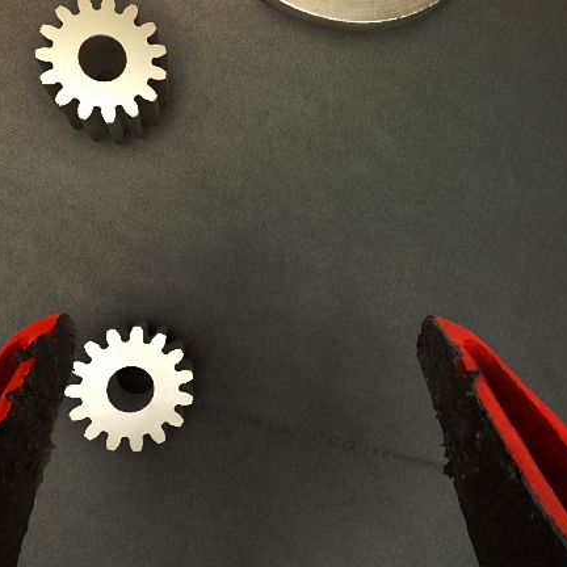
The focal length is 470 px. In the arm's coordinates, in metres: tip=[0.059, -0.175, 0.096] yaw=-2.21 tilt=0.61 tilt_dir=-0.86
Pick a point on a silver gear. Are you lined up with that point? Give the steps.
Silver gear: at (108, 403)
Where the gripper would land if lowered straight down: (219, 314)
Offset right in the image ≈ -0.038 m
Offset up in the image ≈ -0.027 m
Image right, in the arm's axes = (cos(yaw), sin(yaw)) = (cos(-2.21), sin(-2.21)) = (-0.597, -0.803)
Image up, in the arm's axes = (-sin(yaw), cos(yaw)) = (0.803, -0.597)
Move = offset right × image right + offset up × image up = -0.038 × (-0.597, -0.803) + (-0.027) × (0.803, -0.597) = (0.001, 0.047) m
New position = tip + move = (0.059, -0.175) + (0.001, 0.047) = (0.060, -0.128) m
Length of the move = √(0.001² + 0.047²) = 0.047 m
Lined up (within 0.02 m)? 0.047 ≥ 0.02, so no
